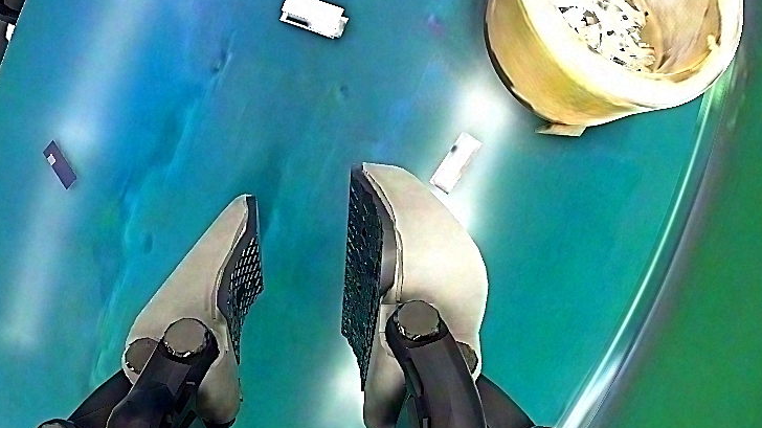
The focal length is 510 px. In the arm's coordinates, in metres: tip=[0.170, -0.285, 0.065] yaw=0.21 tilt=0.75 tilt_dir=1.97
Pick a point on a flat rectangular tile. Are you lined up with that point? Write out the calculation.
Flat rectangular tile: at (461, 162)
Where the gripper would land if it went straight down: (355, 188)
Gap right in the image ~ 0.058 m
Gap up in the image ~ 0.013 m
Image right, in the arm's axes = (cos(yaw), sin(yaw)) = (cos(0.21), sin(0.21)) = (0.978, 0.208)
Image up, in the arm's axes = (-sin(yaw), cos(yaw)) = (-0.208, 0.978)
Move = gap right * image right + gap up * image up = 0.058 * (0.978, 0.208) + 0.013 * (-0.208, 0.978) = (0.054, 0.025) m
New position = tip + move = (0.170, -0.285) + (0.054, 0.025) = (0.224, -0.260) m
Length of the move = sqrt(0.054**2 + 0.025**2) = 0.060 m
Lined up (within 0.02 m)? 0.060 >= 0.02, so no
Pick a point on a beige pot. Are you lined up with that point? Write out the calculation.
Beige pot: at (525, 50)
Where the gripper would land if it went straight down: (355, 188)
Gap right in the image ~ 0.081 m
Gap up in the image ~ 0.060 m
Image right, in the arm's axes = (cos(yaw), sin(yaw)) = (cos(0.21), sin(0.21)) = (0.978, 0.208)
Image up, in the arm's axes = (-sin(yaw), cos(yaw)) = (-0.208, 0.978)
Move = gap right * image right + gap up * image up = 0.081 * (0.978, 0.208) + 0.060 * (-0.208, 0.978) = (0.067, 0.076) m
New position = tip + move = (0.170, -0.285) + (0.067, 0.076) = (0.237, -0.209) m
Length of the move = sqrt(0.067**2 + 0.076**2) = 0.101 m
Lined up (within 0.02 m)? 0.101 >= 0.02, so no
